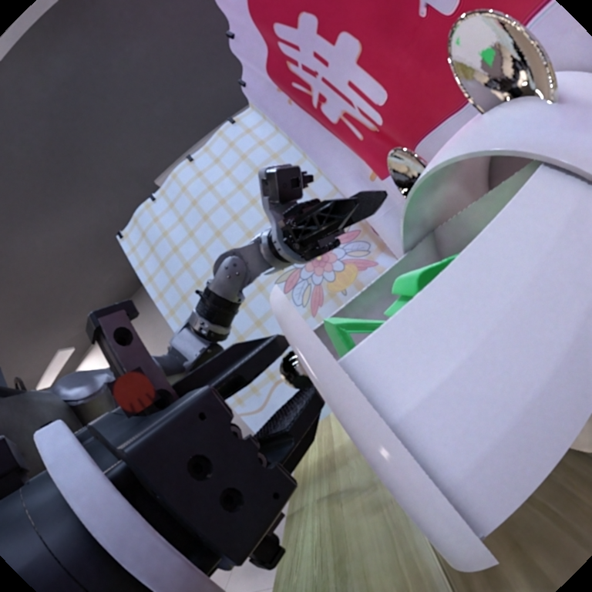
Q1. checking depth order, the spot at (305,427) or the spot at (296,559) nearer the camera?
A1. The spot at (305,427), I think.

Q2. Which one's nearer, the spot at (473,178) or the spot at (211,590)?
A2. Pretty sure it's the spot at (211,590).

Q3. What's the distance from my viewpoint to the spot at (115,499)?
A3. Approximately 3.0 centimetres.

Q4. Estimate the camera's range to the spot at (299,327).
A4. I'd say 6.7 centimetres.

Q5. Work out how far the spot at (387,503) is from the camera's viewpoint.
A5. Looks like 23.1 centimetres.

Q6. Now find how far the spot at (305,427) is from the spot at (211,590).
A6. About 6.8 centimetres, straight-line.

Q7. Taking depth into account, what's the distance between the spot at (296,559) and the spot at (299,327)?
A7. I get 34.4 centimetres.

